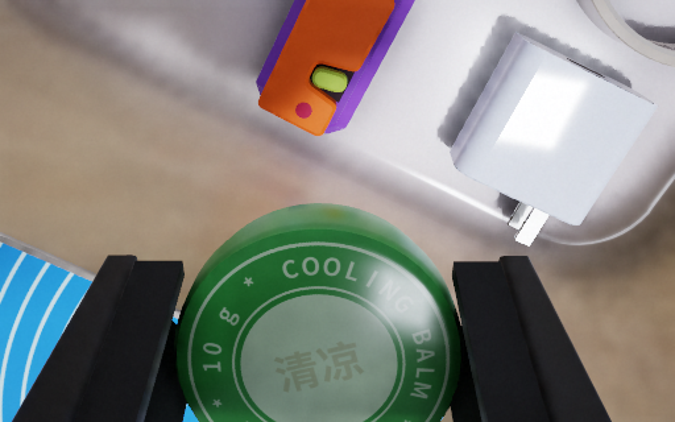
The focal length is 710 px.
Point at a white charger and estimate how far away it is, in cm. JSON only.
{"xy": [533, 96], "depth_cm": 21.7}
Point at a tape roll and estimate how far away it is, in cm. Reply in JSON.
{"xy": [609, 17], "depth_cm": 21.0}
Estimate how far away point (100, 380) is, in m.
0.093
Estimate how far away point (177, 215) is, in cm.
17.9
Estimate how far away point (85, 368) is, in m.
0.094
